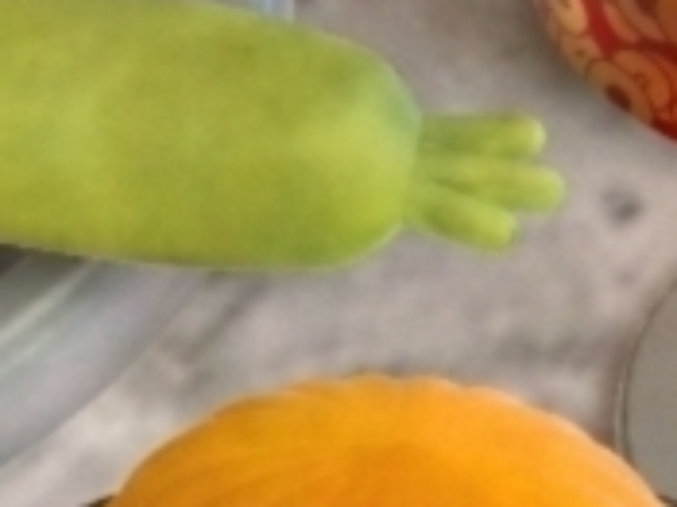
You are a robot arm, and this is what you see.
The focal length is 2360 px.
Prompt: The green toy seen at (261,172) is how far from the camera? I need it in centimetres. Number only.
Response: 20.3

Prompt: From the camera, how far is pixel (597,489)? I need it in centimetres. Number only.
Response: 8.2

Prompt: Are the camera and pixel (40,470) separated by more than 9.8 cm? Answer yes or no.
Response: Yes

Prompt: What's the depth of pixel (346,435) in this frame? I need it in centimetres. Number only.
Response: 8.2

Prompt: closest to cam between pixel (346,191) and pixel (381,9)?
Response: pixel (346,191)

Prompt: What's the distance from my viewpoint to pixel (234,280)? I need it in centimetres. Number only.
Response: 23.6

